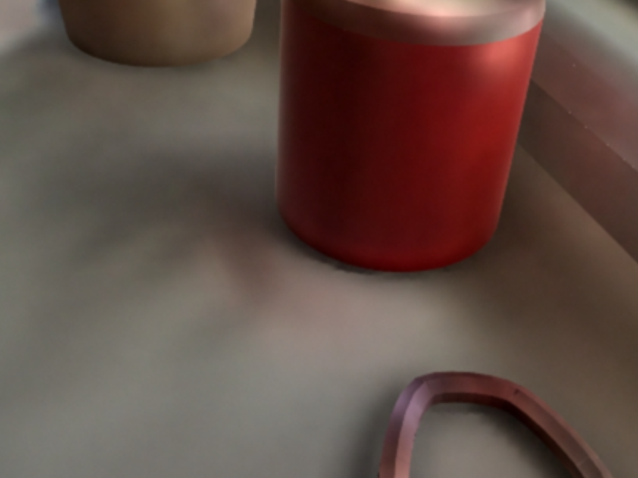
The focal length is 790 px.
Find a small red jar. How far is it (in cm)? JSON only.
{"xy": [397, 161], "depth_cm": 14.3}
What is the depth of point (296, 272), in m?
0.16
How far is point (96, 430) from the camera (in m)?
0.12
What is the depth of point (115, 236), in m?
0.16
